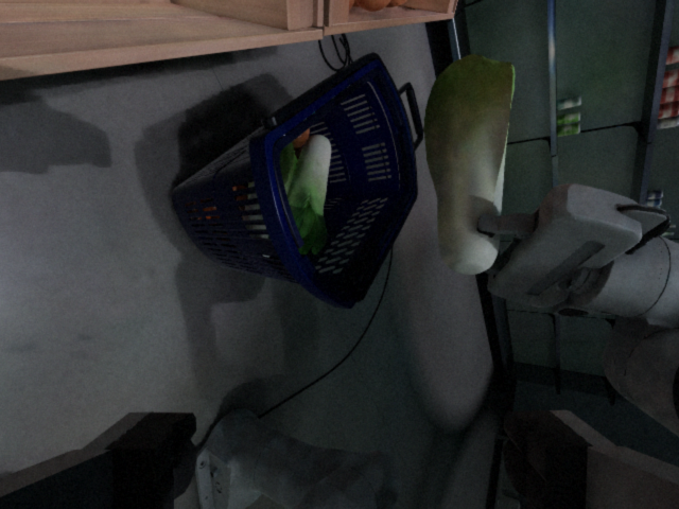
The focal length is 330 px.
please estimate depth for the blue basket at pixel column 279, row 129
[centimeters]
Maybe 43 centimeters.
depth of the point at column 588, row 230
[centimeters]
Maybe 26 centimeters.
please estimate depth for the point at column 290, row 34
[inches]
9 inches, roughly.
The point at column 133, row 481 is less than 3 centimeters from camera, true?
nope
